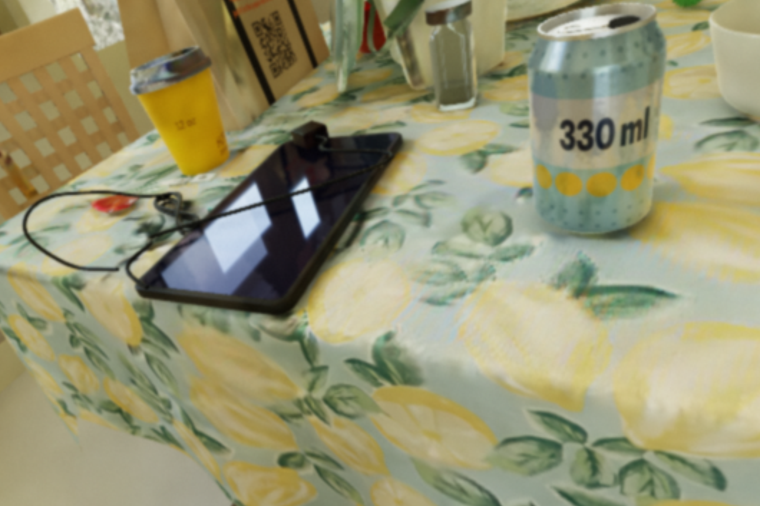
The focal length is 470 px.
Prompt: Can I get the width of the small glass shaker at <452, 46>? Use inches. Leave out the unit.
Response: 1.7

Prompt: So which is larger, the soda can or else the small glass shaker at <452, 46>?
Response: soda can

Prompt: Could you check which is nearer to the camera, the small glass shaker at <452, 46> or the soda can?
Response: soda can

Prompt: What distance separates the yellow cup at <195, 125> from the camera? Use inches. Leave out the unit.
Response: 20.8

